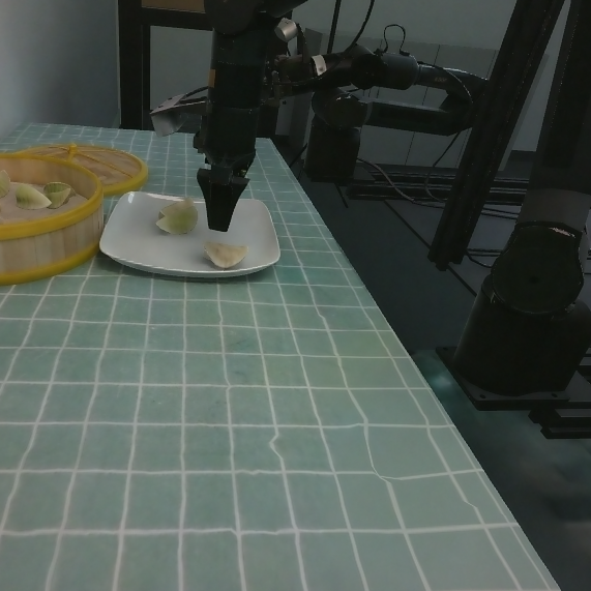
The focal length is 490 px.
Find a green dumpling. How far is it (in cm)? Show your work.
Pixel: (182, 226)
Endpoints: (163, 230), (198, 215)
Apparent size = √((198 - 163)² + (230 - 215)²) = 38 px
Real size ≈ 5.4 cm
Distance = focal length · real size / apparent size = 490 · 5.4 / 38 = 69.6 cm
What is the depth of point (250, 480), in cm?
36.9
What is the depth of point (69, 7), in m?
1.754
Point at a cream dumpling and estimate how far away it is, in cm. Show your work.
Pixel: (211, 249)
Endpoints: (202, 253), (244, 257)
Apparent size = √((244 - 202)² + (257 - 253)²) = 42 px
Real size ≈ 5.5 cm
Distance = focal length · real size / apparent size = 490 · 5.5 / 42 = 64.2 cm
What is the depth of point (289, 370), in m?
0.480
